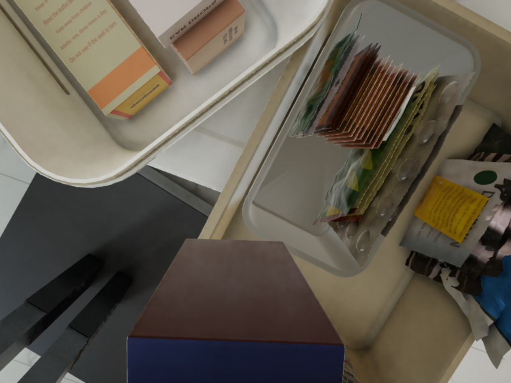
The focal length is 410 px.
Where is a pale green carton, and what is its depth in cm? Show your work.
Position in the image: (122, 87)
Endpoints: (62, 61), (120, 14)
Size in pixels = sqrt((120 - 62)**2 + (61 - 14)**2) = 75 px
Real size ~ 4.7 cm
Depth = focal length * real size / size in pixels = 410 * 4.7 / 75 = 25.7 cm
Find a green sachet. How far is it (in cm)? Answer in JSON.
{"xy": [359, 159], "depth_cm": 27.0}
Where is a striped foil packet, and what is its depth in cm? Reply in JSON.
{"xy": [504, 222], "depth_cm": 25.1}
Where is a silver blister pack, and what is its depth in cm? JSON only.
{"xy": [351, 233], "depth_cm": 24.9}
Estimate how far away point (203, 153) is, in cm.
31.7
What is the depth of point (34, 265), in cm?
114.5
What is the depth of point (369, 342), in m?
0.333
